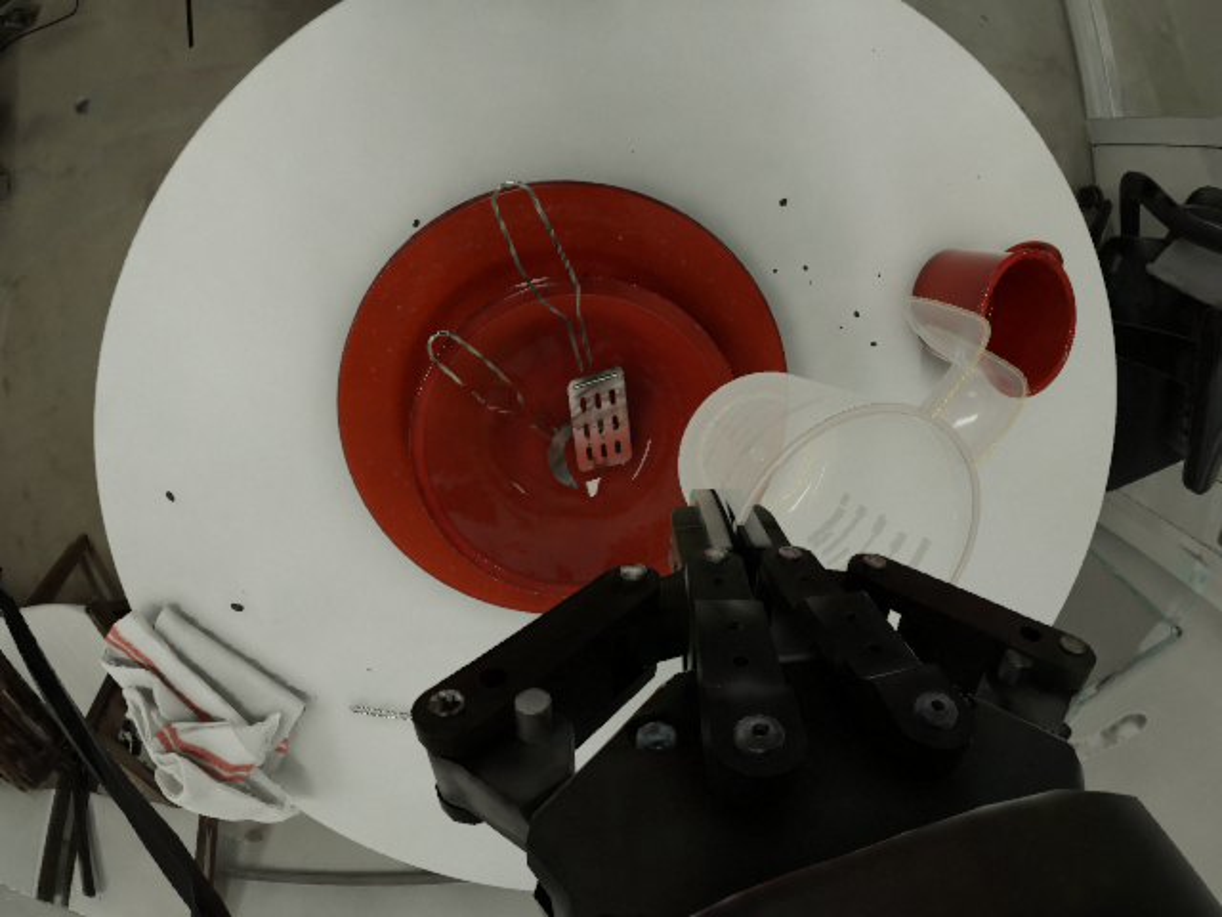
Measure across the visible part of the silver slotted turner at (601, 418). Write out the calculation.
Physical size ~ 3.0 cm
Opposite edges: (573, 422), (628, 415)
Size in pixels = sqrt((628 - 573)**2 + (422 - 415)**2) = 55 px
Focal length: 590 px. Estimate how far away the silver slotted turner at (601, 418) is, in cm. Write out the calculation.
Depth = focal length * physical size / size in pixels = 590 * 3.0 / 55 = 32.2 cm
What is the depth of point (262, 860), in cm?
83.7
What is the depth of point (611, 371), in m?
0.29
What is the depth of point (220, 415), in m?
0.32
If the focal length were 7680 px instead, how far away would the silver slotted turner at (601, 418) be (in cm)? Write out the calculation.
Depth = focal length * physical size / size in pixels = 7680 * 3.0 / 55 = 418.9 cm
